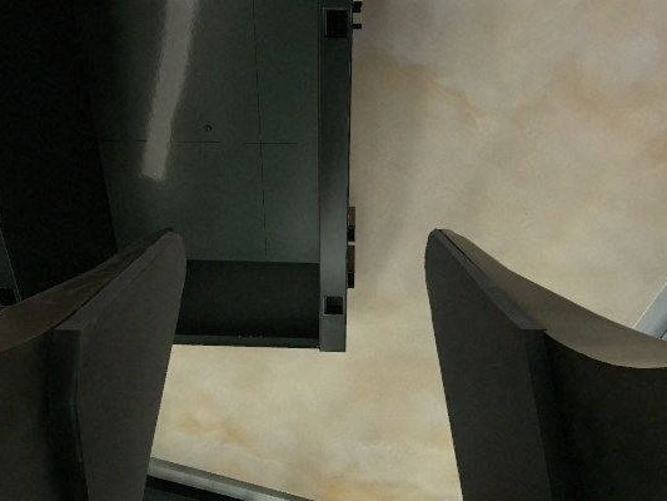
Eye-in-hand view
The distance between the lens and pixel x=658, y=330 is 316 millimeters.
From the look of it, pixel x=290, y=189 is 264 millimeters from the camera.
As the crow flies, pixel x=294, y=158 to pixel x=451, y=198 is 71 millimeters.
The nearer to the camera, of pixel x=601, y=266 and pixel x=333, y=431, is pixel x=601, y=266.
In this image, the depth of pixel x=11, y=484 is roughly 72 millimeters.
The distance between the camera and pixel x=294, y=158 comes out to 257 millimeters.
A string stretched from pixel x=601, y=266 to pixel x=11, y=484 would measure 266 millimeters.
In camera coordinates, pixel x=451, y=198 has a depth of 267 millimeters.
